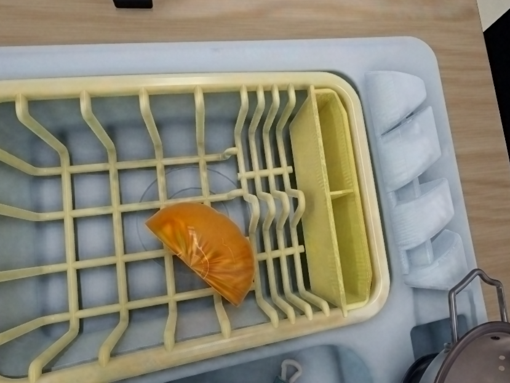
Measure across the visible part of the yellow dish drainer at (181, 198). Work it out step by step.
Actual span ≈ 13.2 cm
Endpoints: (178, 73), (186, 363)
Span in the image = √((186 - 178)² + (363 - 73)²) = 290 px
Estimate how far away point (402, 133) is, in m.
0.19
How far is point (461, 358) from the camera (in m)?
0.19
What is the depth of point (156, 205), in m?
0.22
